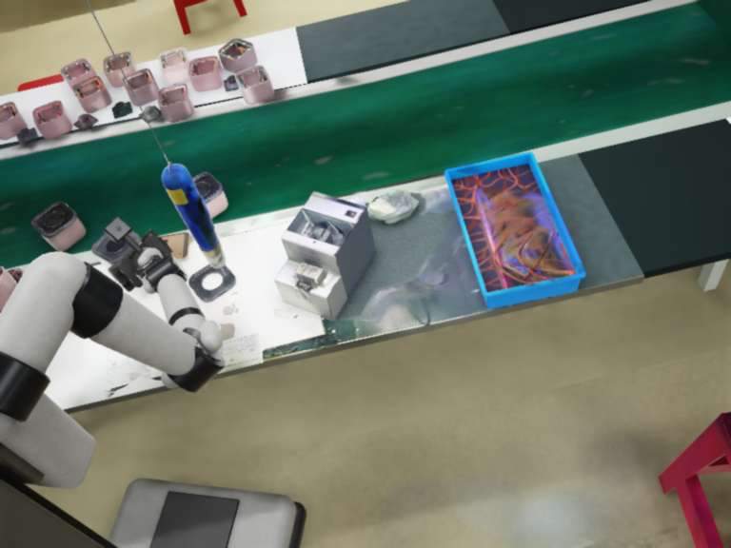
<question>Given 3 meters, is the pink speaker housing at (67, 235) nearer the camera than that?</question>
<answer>yes</answer>
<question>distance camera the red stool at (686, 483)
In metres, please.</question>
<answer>Looks like 1.69 meters.</answer>
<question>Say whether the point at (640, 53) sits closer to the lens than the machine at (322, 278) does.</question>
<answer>no</answer>
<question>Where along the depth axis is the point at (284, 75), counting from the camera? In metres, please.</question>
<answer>Roughly 1.93 meters from the viewpoint.</answer>
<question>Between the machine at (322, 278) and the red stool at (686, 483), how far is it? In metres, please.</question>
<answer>Straight line: 1.05 meters.</answer>
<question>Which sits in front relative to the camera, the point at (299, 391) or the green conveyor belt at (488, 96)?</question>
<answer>It looks like the green conveyor belt at (488, 96) is nearer.</answer>
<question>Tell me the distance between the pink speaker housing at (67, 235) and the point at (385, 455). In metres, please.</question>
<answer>Around 1.04 meters, point to point.</answer>
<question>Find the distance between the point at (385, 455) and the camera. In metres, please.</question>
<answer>Depth: 2.01 meters.</answer>
